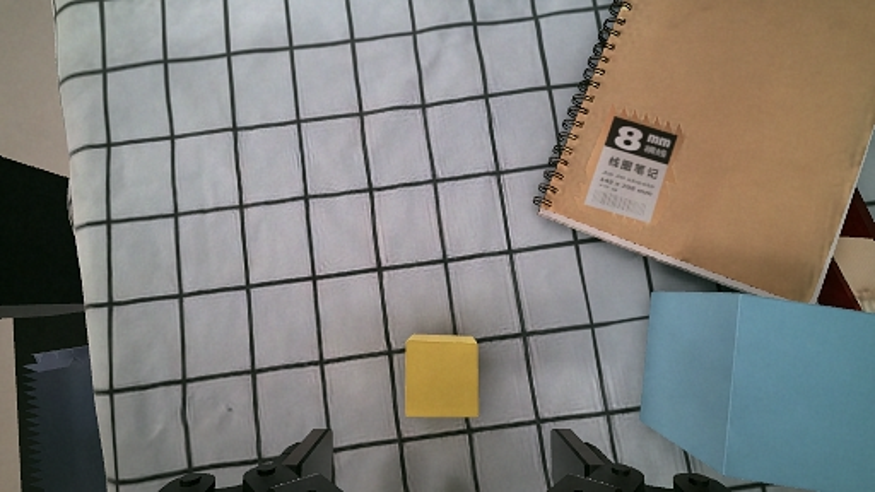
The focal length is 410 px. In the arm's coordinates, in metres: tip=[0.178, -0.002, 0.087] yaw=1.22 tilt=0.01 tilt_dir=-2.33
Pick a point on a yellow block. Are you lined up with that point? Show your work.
Yellow block: at (448, 385)
Going straight down, the gripper lands at: (441, 407)
Gap right in the image ≈ 0.003 m
Gap up in the image ≈ 0.020 m
Image right, in the arm's axes = (cos(yaw), sin(yaw)) = (cos(1.22), sin(1.22)) = (0.344, 0.939)
Image up, in the arm's axes = (-sin(yaw), cos(yaw)) = (-0.939, 0.344)
Move = gap right * image right + gap up * image up = 0.003 * (0.344, 0.939) + 0.020 * (-0.939, 0.344) = (-0.018, 0.010) m
Target = tip + move = (0.178, -0.002) + (-0.018, 0.010) = (0.160, 0.008) m
Length of the move = sqrt((-0.018)^2 + 0.010^2) = 0.021 m
Lined up (within 0.02 m)? 0.021 >= 0.02, so no
